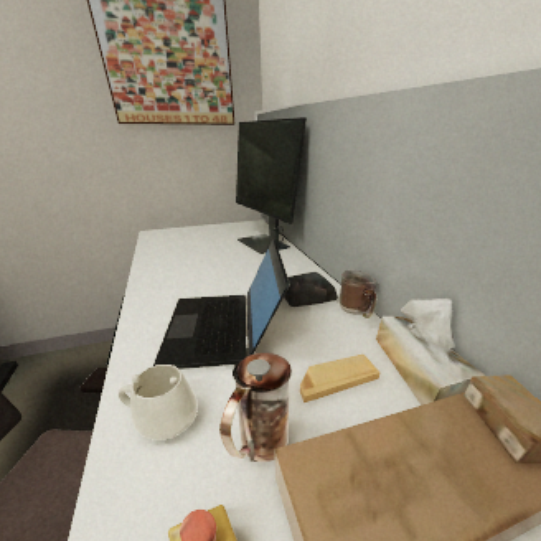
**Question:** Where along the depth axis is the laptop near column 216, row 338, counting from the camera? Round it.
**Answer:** It's 77 centimetres away.

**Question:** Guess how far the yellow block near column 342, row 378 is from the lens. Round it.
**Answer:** Roughly 60 centimetres from the viewpoint.

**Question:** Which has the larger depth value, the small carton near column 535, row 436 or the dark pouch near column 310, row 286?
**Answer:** The dark pouch, by depth.

